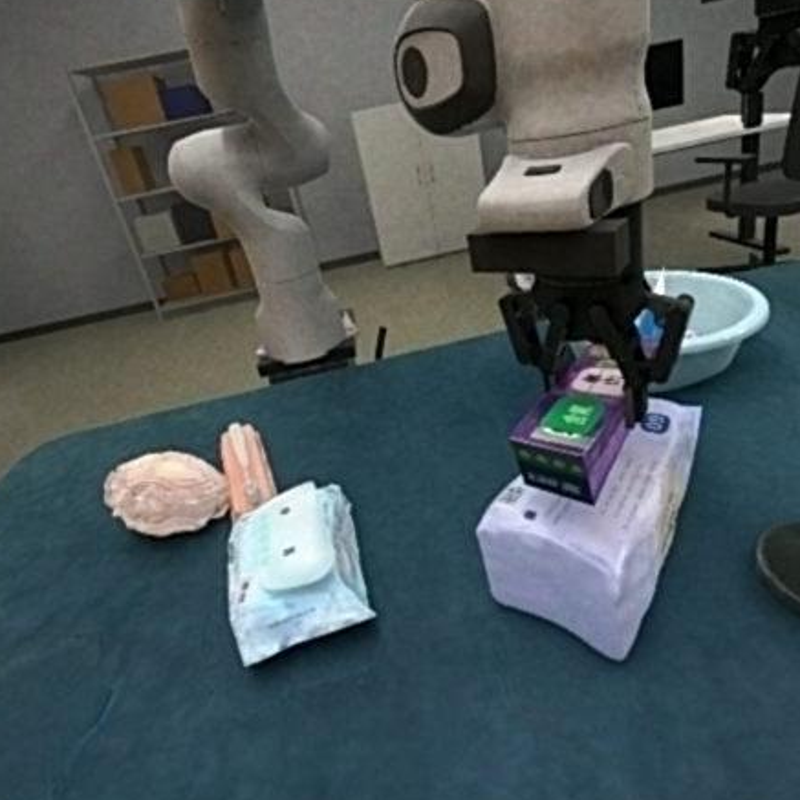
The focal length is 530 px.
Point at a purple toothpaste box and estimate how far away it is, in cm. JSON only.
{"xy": [566, 418], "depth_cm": 37.0}
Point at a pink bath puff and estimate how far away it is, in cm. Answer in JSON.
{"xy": [138, 484], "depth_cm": 53.9}
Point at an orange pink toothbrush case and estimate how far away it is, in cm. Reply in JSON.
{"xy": [233, 464], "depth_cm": 64.6}
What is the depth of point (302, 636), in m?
0.402
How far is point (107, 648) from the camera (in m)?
0.457
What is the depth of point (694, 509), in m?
0.477
